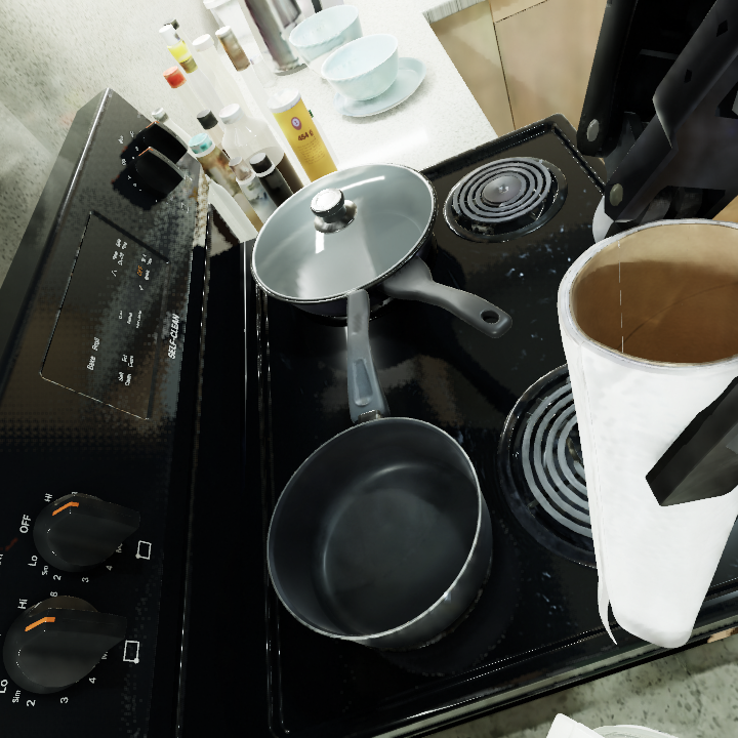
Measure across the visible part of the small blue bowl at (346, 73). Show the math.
Real span ≈ 15.7 cm
Opposite edges: (331, 85), (397, 52)
Span in pixels = sqrt((397 - 331)^2 + (85 - 52)^2) = 74 px
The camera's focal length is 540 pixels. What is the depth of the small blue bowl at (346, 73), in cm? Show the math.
Distance from the camera = focal length * real span / span in pixels = 540 * 15.7 / 74 = 114.6 cm
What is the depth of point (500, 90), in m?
1.669
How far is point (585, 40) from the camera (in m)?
1.616
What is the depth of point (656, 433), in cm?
12.0
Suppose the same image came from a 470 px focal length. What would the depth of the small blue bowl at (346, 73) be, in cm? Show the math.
Distance from the camera = focal length * real span / span in pixels = 470 * 15.7 / 74 = 99.7 cm
